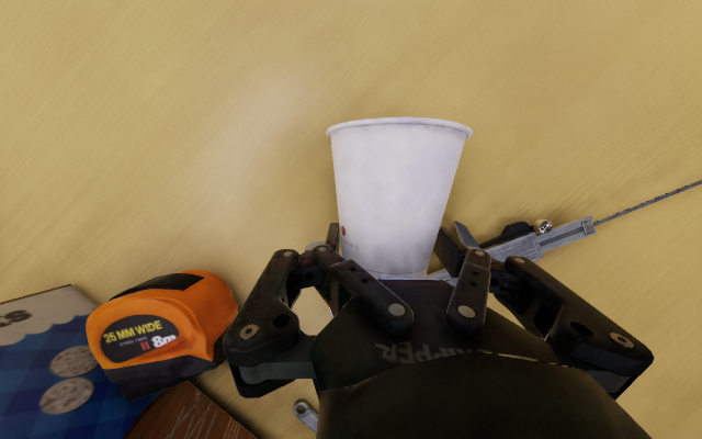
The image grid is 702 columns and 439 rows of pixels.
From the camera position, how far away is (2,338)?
0.452 feet

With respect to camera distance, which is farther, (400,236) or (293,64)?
(293,64)

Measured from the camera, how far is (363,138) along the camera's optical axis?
0.111m

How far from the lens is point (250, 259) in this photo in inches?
7.41

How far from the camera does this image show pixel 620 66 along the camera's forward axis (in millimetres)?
177

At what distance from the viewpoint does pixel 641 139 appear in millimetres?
183

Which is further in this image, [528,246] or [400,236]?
[528,246]

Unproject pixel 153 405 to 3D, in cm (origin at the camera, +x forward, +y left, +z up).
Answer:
(16.1, 15.5, -14.5)

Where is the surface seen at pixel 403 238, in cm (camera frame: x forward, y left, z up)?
(11.9, -3.0, -1.1)

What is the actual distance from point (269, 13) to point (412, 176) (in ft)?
0.615

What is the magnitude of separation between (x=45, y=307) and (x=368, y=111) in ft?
0.997

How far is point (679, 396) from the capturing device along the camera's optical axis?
207 mm

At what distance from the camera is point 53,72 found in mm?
171

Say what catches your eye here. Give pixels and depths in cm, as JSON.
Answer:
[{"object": "white paper cup", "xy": [405, 182], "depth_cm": 10.9}, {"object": "silver wrench", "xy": [310, 411], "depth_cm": 19.6}, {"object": "silver caliper", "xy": [517, 243], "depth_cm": 17.5}, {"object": "orange tape measure", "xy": [153, 325], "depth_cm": 13.9}]

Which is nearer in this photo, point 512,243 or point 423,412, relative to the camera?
point 423,412

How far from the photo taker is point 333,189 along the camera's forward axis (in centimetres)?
18.3

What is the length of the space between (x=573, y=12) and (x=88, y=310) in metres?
0.486

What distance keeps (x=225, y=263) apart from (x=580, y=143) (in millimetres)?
336
